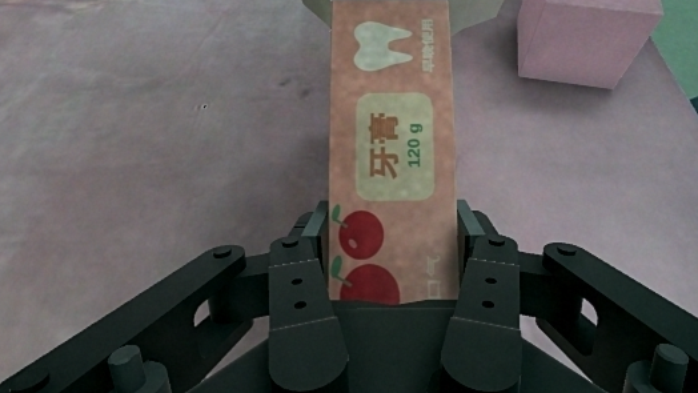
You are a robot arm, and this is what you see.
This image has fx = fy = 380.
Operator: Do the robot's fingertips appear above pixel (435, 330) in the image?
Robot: yes
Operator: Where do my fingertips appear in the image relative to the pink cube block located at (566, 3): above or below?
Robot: below
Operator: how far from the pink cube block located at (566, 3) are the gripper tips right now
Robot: 182 mm
